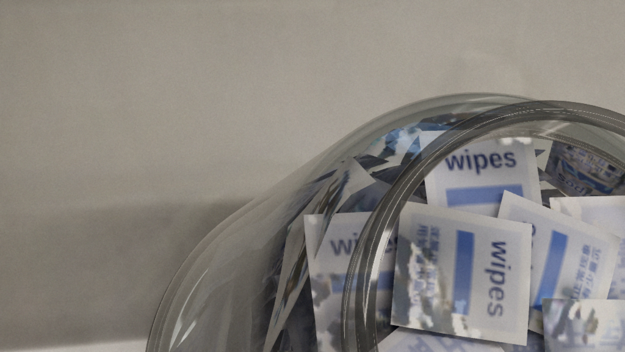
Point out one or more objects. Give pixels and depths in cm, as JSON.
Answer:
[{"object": "sachet", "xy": [473, 258], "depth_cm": 72.8}]

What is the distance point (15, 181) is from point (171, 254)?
84 mm

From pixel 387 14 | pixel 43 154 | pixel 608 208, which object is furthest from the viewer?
pixel 387 14

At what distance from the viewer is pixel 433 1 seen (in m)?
0.976

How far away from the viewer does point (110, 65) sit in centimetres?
90.7

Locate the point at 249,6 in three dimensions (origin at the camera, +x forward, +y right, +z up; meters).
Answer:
(0.939, -0.032, 0.088)

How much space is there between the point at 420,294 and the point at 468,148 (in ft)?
0.232

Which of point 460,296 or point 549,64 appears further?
point 549,64

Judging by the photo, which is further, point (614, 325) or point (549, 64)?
point (549, 64)

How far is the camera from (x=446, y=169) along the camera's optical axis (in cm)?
74.6

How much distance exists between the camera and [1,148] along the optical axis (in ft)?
2.883

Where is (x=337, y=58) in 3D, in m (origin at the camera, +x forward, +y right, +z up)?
(0.950, 0.013, 0.061)

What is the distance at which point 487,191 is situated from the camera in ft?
2.459

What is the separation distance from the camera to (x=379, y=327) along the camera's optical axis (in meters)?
0.721

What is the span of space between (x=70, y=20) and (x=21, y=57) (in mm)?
32

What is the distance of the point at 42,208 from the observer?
0.879m

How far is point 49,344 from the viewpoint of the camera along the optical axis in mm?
866

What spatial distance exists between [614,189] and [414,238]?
0.383ft
